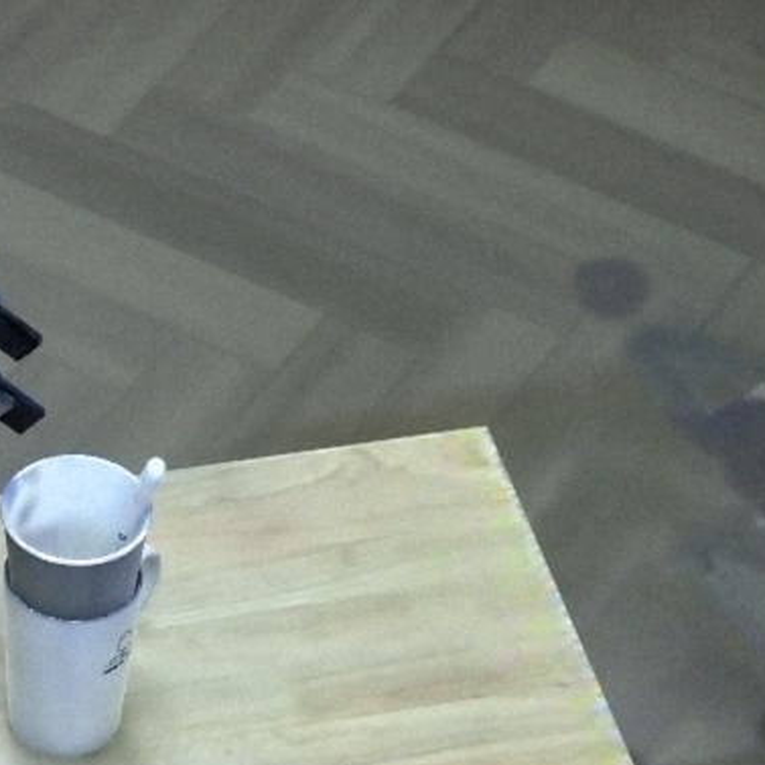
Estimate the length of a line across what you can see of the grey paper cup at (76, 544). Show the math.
True span ≈ 10.2 cm
Opposite edges: (76, 454), (76, 620)
Span in the image = 620 - 454 = 166 px
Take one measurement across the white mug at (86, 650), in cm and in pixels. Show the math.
True span ≈ 7.6 cm
Opposite edges: (6, 650), (131, 650)
Span in the image = 131 - 6 = 125 px
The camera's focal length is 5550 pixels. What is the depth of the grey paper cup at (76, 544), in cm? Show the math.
Depth = focal length × true span / span in the image = 5550 × 10.2 / 166 = 341.0 cm
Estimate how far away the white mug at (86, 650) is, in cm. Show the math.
Depth = focal length × true span / span in the image = 5550 × 7.6 / 125 = 337.4 cm
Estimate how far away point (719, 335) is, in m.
4.774
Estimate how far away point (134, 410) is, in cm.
464.4
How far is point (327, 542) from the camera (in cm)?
358.5
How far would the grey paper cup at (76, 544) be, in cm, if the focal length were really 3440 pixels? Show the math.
Depth = focal length × true span / span in the image = 3440 × 10.2 / 166 = 211.4 cm
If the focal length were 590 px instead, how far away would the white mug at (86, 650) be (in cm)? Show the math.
Depth = focal length × true span / span in the image = 590 × 7.6 / 125 = 35.9 cm
